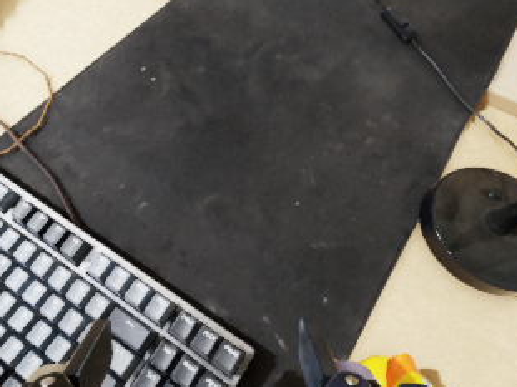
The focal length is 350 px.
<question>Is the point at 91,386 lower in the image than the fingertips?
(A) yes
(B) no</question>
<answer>(A) yes</answer>
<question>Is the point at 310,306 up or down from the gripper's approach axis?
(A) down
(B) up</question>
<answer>(A) down</answer>
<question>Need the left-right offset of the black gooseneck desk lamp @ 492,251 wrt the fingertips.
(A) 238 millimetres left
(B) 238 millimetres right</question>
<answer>(B) 238 millimetres right</answer>
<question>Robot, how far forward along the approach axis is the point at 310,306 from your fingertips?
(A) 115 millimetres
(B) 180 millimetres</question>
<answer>(A) 115 millimetres</answer>
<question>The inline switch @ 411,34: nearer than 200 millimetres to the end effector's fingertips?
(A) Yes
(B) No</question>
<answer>(B) No</answer>
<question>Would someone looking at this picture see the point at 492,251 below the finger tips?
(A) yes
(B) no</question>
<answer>(B) no</answer>
